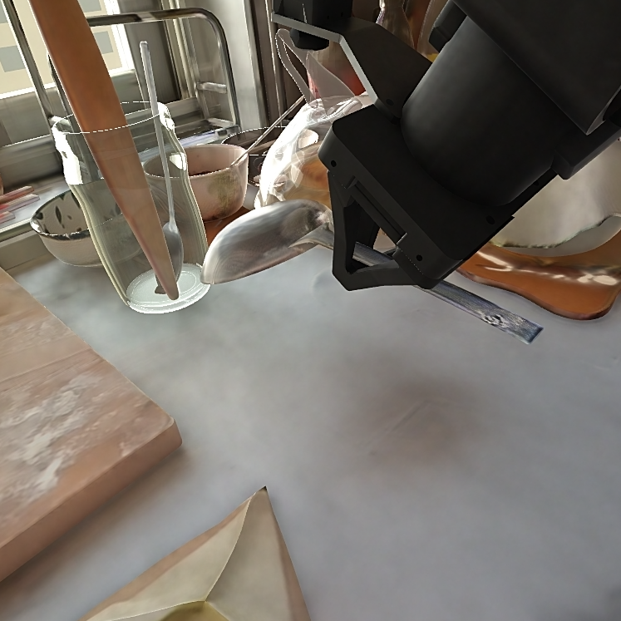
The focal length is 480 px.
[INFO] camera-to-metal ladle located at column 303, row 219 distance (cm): 28.5
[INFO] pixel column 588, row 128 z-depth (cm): 12.7
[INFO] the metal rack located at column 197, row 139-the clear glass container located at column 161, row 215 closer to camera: clear glass container
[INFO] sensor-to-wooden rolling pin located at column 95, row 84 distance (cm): 32.6
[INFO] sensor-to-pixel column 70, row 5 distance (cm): 31.2
